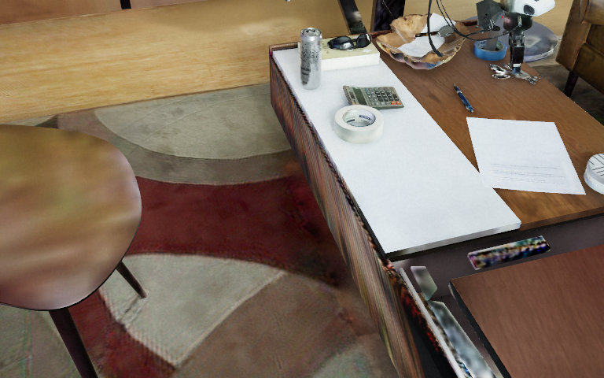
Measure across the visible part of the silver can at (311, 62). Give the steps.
Real size: about 16.1 cm
Edge pixels: (311, 27), (311, 90)
Apparent size = 90 - 27 = 63 px
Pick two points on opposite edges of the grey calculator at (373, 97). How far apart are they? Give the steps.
Real size: about 14.2 cm
Edge pixels: (346, 97), (400, 98)
Apparent size = sqrt((400 - 346)^2 + (98 - 97)^2) = 54 px
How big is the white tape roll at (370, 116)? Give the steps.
Real size: about 11.4 cm
Edge pixels: (334, 124), (383, 124)
Apparent size = 383 - 334 = 49 px
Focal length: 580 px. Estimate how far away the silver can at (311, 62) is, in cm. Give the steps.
Distance from the camera = focal length * real size / apparent size = 580 * 16.1 / 63 = 148.2 cm
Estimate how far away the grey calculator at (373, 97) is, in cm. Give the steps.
Distance from the camera = focal length * real size / apparent size = 580 * 14.2 / 54 = 152.5 cm
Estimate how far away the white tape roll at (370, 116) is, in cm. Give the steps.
Distance from the camera = focal length * real size / apparent size = 580 * 11.4 / 49 = 134.9 cm
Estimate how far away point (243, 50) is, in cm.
262.7
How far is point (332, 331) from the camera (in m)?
1.44
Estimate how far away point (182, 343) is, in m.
1.41
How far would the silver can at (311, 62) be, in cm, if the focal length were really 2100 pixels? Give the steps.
Distance from the camera = focal length * real size / apparent size = 2100 * 16.1 / 63 = 536.7 cm
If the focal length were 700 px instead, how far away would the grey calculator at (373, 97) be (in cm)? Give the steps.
Distance from the camera = focal length * real size / apparent size = 700 * 14.2 / 54 = 184.1 cm
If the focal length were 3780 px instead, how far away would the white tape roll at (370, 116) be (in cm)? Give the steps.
Distance from the camera = focal length * real size / apparent size = 3780 * 11.4 / 49 = 879.4 cm
